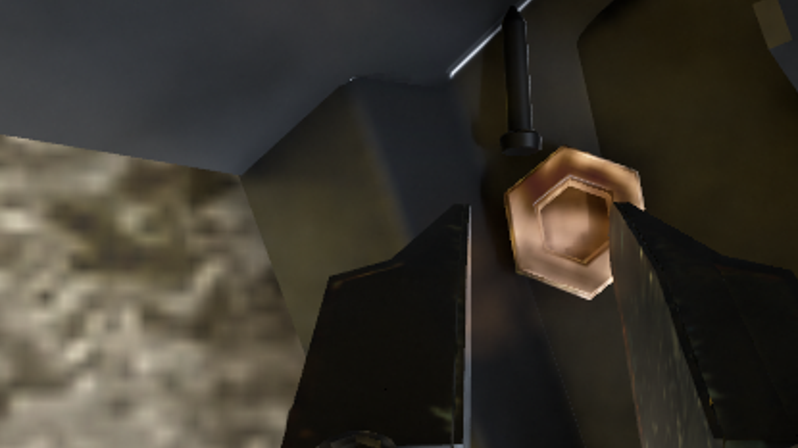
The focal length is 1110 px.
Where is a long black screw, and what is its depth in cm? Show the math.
Position in the image: (514, 68)
Edges: (521, 15), (521, 155)
Apparent size = 155 - 15 = 140 px
Real size ≈ 2.5 cm
Distance from the camera = focal length · real size / apparent size = 1110 · 2.5 / 140 = 19.8 cm
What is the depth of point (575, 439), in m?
0.19
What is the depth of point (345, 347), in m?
0.09
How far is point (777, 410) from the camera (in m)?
0.08
